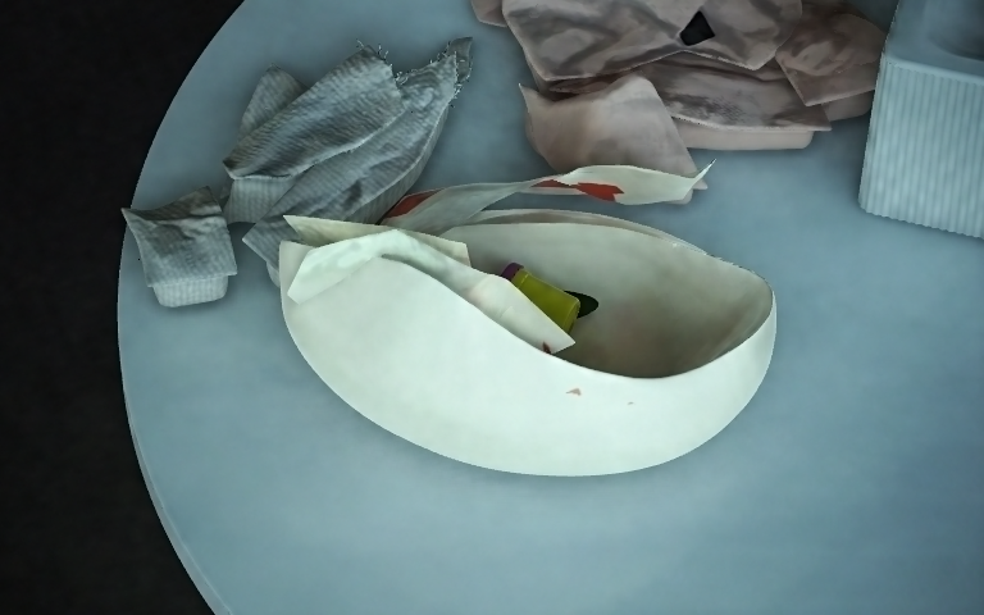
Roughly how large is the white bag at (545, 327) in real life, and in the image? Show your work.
Actual size ≈ 32.2 cm
Endpoints: (308, 363), (773, 294)
Size in pixels = √((773 − 308)² + (363 − 294)²) = 470 px
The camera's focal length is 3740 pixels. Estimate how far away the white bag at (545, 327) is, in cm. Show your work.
Distance = focal length × actual size ÷ size in pixels = 3740 × 32.2 ÷ 470 = 256.2 cm
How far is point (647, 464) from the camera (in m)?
2.534
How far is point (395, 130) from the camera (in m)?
2.721
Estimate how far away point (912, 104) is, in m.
2.615
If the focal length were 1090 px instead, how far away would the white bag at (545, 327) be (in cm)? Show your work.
Distance = focal length × actual size ÷ size in pixels = 1090 × 32.2 ÷ 470 = 74.7 cm
